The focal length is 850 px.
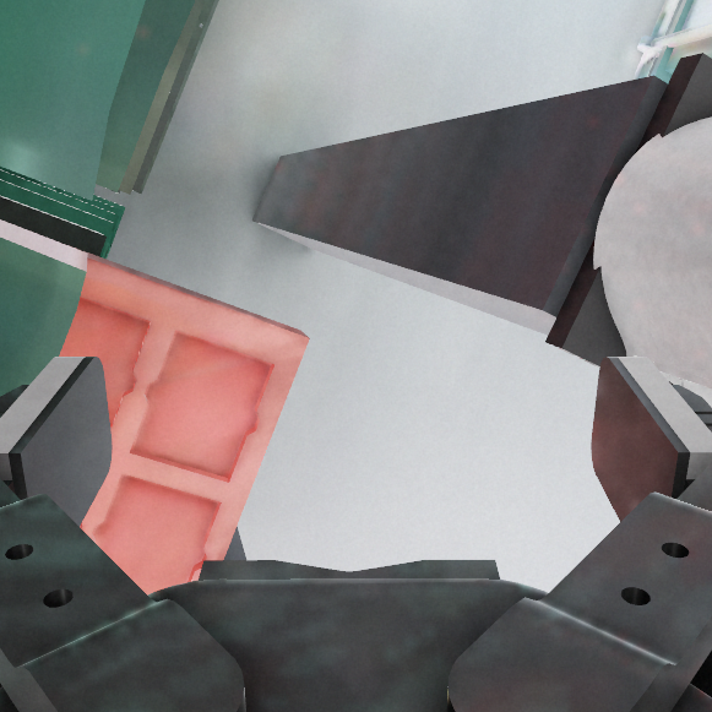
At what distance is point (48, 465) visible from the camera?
4.76 inches

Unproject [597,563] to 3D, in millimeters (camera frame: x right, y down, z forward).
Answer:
(22, 19, 79)

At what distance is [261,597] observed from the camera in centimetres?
8.4

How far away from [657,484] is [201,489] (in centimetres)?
51.6

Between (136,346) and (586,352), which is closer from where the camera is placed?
(586,352)

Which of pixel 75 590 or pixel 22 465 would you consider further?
pixel 22 465

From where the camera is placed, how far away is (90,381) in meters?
0.140

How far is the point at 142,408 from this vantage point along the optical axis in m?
0.585

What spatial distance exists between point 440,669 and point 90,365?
87 mm

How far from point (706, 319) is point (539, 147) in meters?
0.209

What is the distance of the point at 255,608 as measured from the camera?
8.2 cm

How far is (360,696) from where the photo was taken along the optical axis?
0.234 feet

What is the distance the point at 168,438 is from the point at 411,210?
0.306 metres

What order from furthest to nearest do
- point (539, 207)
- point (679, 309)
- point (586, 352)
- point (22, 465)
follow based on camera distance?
point (539, 207)
point (586, 352)
point (679, 309)
point (22, 465)

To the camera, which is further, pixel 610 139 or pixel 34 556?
pixel 610 139

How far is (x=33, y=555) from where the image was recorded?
0.262ft

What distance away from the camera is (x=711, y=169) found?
40.1 centimetres

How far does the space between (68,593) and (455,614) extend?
0.035 m

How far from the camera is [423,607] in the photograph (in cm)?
8.2

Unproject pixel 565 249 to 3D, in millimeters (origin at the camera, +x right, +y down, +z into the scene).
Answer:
(117, -59, 473)

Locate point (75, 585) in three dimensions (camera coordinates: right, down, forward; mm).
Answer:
(-25, 20, 76)

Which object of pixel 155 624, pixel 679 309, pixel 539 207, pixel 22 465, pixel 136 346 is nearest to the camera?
pixel 155 624
